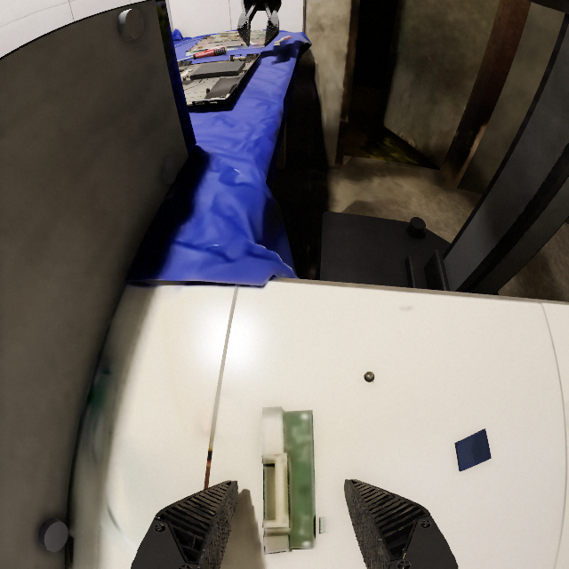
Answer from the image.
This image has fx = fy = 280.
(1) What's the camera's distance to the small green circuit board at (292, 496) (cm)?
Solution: ~13 cm
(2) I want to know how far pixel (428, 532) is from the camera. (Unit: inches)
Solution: ~3 in
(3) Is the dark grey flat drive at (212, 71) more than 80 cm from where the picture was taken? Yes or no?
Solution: no
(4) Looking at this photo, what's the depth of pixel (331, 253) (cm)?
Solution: ~79 cm
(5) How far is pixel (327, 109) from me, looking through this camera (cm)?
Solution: ~117 cm
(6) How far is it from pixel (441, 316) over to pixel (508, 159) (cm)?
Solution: ~42 cm
